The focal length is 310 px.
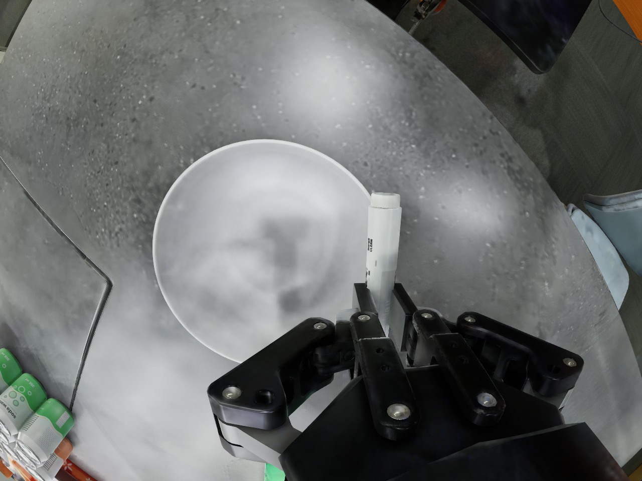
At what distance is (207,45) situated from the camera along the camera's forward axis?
222 mm

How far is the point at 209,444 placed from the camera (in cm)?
35.4

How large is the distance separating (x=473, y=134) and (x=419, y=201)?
80mm

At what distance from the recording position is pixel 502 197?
25.6 cm

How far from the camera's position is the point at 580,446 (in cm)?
3.0

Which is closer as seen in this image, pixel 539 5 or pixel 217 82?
pixel 217 82

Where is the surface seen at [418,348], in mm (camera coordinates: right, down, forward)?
(39, 43, 114)

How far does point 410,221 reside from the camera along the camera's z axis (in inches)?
10.40

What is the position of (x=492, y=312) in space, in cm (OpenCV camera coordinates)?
(18.3, 7.7, 29.0)

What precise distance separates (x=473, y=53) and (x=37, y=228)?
1.495 meters

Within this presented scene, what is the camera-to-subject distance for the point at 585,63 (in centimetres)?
100.4

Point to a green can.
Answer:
[58,422]

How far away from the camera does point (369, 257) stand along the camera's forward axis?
0.153 m

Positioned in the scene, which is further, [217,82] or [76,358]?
[76,358]

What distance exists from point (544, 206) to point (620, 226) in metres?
0.650

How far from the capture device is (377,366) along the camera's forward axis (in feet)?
0.282

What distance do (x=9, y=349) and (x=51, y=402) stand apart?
0.131 m

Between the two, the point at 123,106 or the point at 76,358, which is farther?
the point at 76,358
